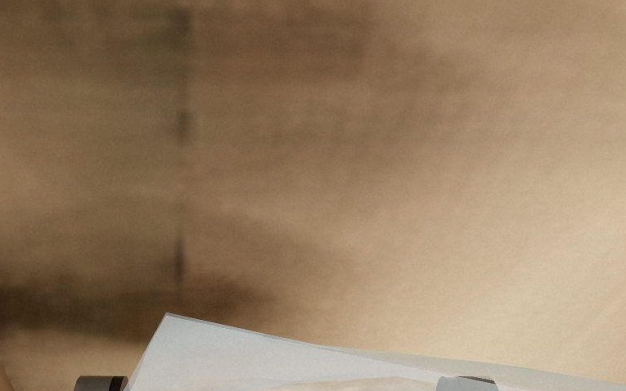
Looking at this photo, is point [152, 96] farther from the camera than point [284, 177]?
no

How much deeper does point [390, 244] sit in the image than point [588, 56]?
4.8cm

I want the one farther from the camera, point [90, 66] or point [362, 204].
point [362, 204]

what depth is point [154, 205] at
17.0cm

